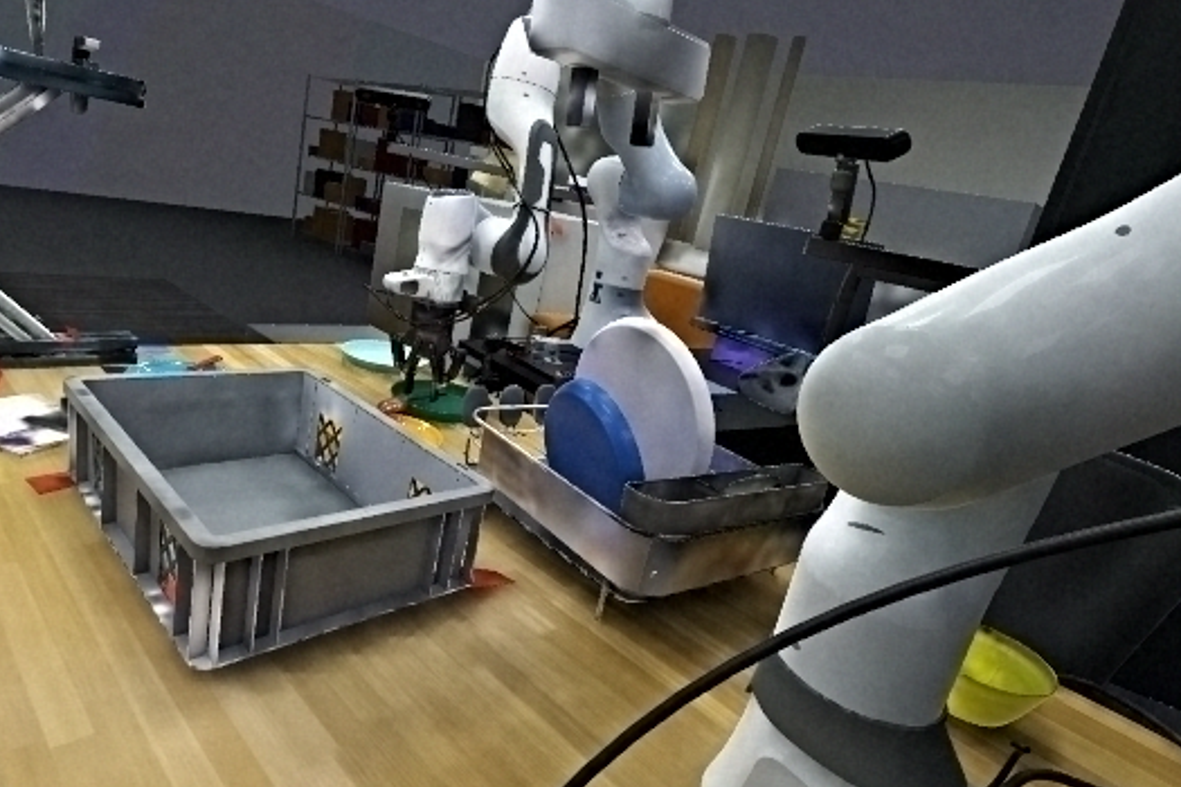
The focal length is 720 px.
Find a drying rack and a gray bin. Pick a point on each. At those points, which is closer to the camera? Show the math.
Drying rack: at (698, 522), depth ~ 70.5 cm
Gray bin: at (246, 468), depth ~ 91.6 cm
Compare the depths: 70.5 < 91.6
Closer: drying rack
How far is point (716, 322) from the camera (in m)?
2.024
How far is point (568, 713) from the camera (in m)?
0.605
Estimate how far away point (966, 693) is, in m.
0.681
